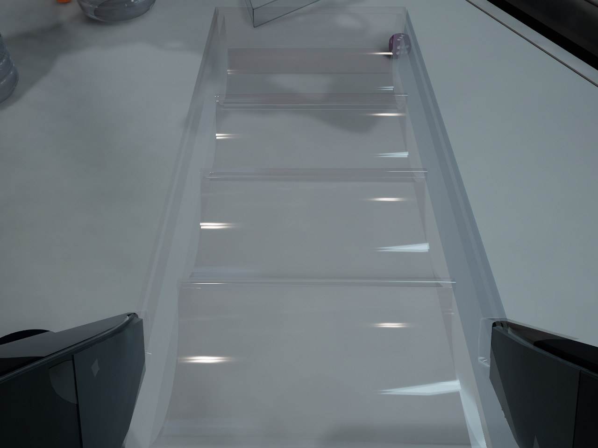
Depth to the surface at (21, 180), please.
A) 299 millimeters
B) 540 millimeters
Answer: A) 299 millimeters
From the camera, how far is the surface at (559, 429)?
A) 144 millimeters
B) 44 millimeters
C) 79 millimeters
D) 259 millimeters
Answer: C) 79 millimeters
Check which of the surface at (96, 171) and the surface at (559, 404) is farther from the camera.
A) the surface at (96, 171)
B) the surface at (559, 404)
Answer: A) the surface at (96, 171)
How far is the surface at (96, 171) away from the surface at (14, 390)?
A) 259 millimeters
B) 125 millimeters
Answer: A) 259 millimeters
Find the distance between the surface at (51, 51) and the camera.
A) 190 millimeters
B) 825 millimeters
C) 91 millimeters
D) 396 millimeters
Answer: D) 396 millimeters
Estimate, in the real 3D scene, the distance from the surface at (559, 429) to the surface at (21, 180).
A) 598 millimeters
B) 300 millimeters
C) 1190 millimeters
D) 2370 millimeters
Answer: B) 300 millimeters
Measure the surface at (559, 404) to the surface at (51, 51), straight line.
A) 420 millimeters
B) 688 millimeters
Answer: A) 420 millimeters
